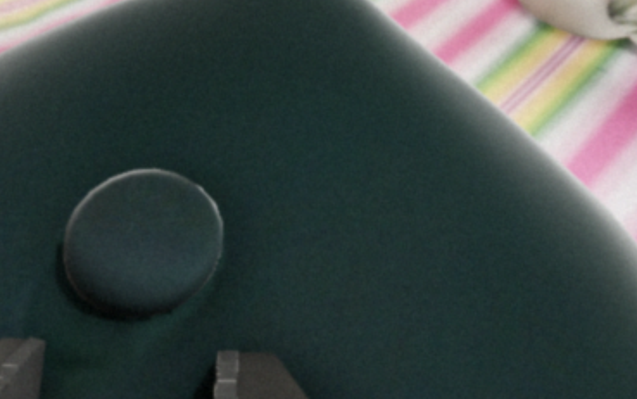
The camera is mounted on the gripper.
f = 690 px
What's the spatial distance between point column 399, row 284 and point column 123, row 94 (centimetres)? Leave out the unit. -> 3.8
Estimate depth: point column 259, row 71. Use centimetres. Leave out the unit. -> 7.9
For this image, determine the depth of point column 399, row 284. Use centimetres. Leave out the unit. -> 6.5
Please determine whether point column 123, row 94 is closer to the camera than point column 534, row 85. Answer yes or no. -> yes
